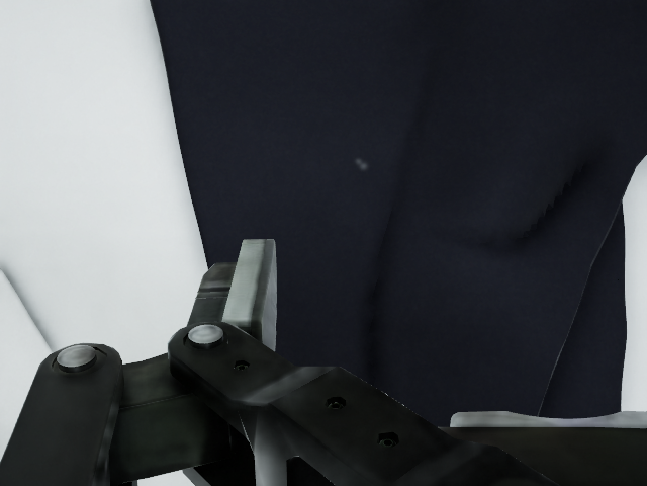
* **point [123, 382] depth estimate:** 109 millimeters.
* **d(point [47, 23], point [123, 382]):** 287 millimeters.
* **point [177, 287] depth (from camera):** 330 millimeters.
